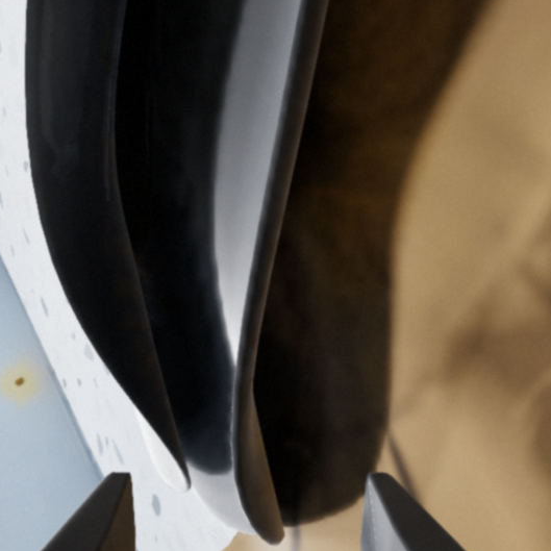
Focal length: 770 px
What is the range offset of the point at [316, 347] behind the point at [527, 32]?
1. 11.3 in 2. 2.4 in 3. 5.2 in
2. 2.4 in

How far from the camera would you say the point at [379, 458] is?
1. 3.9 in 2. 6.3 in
2. 6.3 in

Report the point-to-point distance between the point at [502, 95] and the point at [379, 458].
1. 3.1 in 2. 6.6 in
1. 3.1 in

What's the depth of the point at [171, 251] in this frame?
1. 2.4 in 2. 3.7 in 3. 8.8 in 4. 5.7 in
3. 8.8 in

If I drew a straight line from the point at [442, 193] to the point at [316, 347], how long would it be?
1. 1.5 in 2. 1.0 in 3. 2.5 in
3. 2.5 in

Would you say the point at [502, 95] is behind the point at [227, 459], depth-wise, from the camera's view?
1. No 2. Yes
1. No

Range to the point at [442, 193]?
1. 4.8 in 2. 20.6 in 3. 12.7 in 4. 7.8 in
1. 4.8 in

